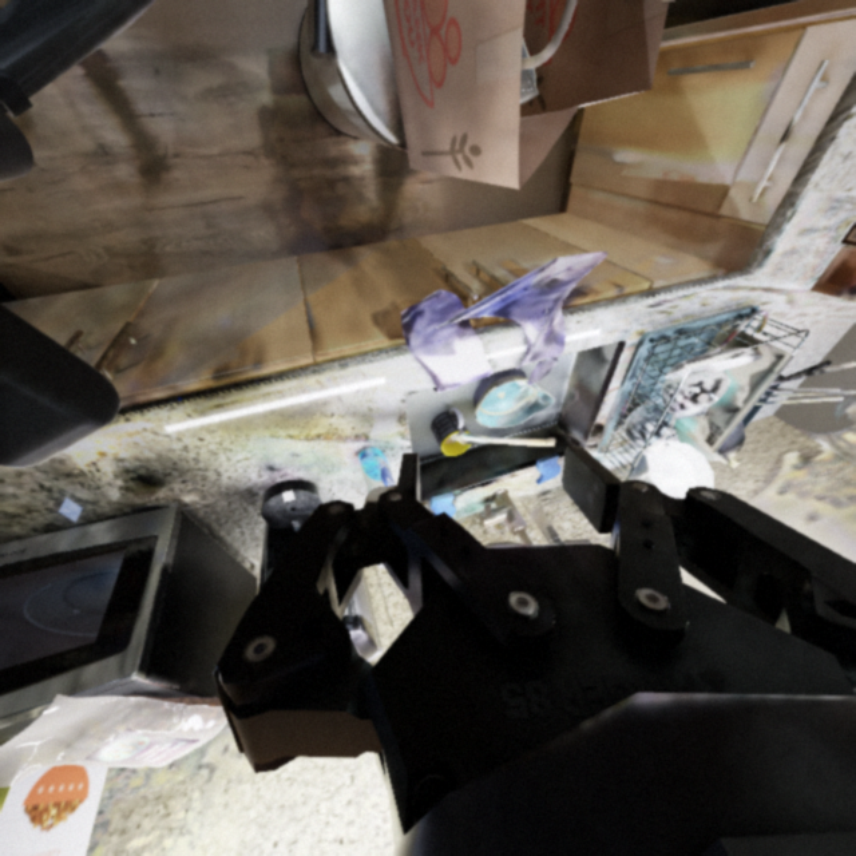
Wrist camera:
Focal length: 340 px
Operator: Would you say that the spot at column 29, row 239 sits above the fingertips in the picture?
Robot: yes
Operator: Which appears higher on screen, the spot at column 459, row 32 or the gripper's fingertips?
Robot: the spot at column 459, row 32
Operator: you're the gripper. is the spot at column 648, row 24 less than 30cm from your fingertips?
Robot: no
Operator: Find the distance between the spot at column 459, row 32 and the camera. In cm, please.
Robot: 32.5
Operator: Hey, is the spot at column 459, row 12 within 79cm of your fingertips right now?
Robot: yes
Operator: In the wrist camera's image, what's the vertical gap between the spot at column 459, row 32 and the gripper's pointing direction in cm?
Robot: up: 32.2
